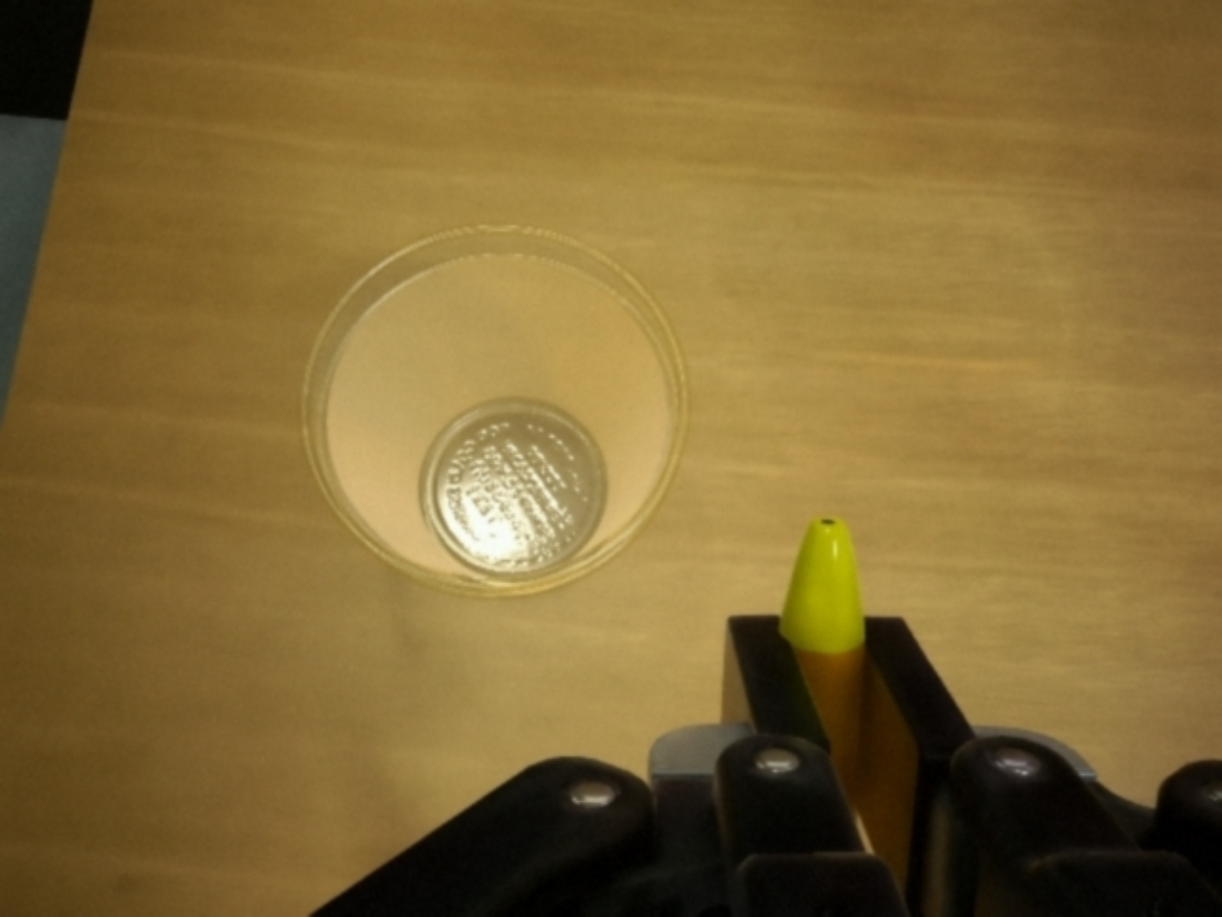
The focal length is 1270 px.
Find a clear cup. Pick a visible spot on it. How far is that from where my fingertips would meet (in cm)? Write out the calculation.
Where the fingertips would meet: at (807, 682), depth ≈ 17.0 cm
Clear cup: at (463, 398), depth ≈ 37.2 cm
Forward = object depth − fingertip depth = 37.2 − 17.0 = 20.2 cm
Right of the fingertips ≈ -7.0 cm
Down from the fingertips ≈ -4.8 cm
Total distance = √(forward² + right² + down²) = √(20.2² + (-7.0)² + (-4.8)²) = 21.9 cm
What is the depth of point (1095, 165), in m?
0.416
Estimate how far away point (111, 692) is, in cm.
36.0
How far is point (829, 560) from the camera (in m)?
0.154
